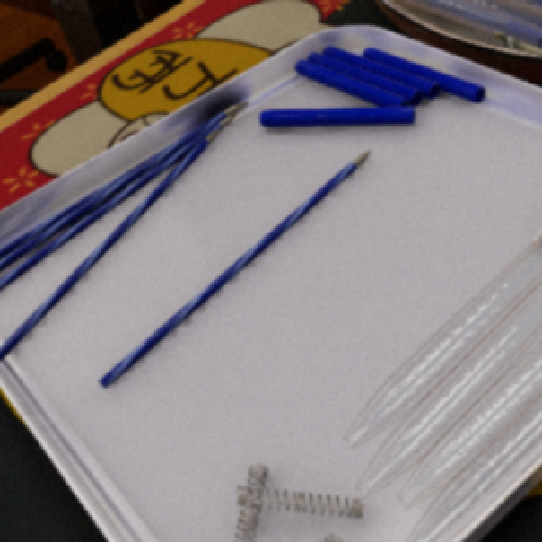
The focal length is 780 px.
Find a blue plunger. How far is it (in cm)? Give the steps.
Location: (286, 117)
Edge pixels: (258, 118), (416, 115)
Size in pixels = √((416 - 258)² + (118 - 115)²) = 158 px
Actual size ≈ 5.7 cm
Depth = focal length × actual size / size in pixels = 780 × 5.7 / 158 = 28.1 cm
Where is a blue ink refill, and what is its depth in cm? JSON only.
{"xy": [194, 133], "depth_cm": 28.2}
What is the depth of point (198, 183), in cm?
26.7
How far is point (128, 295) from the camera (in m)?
0.232
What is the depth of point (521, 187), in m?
0.236
